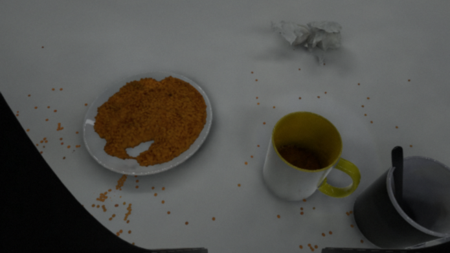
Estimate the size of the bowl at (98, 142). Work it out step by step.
Real span ≈ 18.7 cm
Edges: (84, 144), (209, 102)
Apparent span = √((209 − 84)² + (144 − 102)²) = 132 px
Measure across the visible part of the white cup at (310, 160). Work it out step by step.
Real span ≈ 10.9 cm
Edges: (308, 111), (312, 193)
Apparent span = √((312 − 308)² + (193 − 111)²) = 82 px
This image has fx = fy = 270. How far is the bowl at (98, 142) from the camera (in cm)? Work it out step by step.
Depth = focal length × real span / apparent span = 270 × 18.7 / 132 = 38.2 cm
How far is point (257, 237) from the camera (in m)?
0.347
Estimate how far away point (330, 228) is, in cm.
35.8
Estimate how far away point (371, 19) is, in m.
0.590
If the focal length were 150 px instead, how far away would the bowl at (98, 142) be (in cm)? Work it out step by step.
Depth = focal length × real span / apparent span = 150 × 18.7 / 132 = 21.2 cm
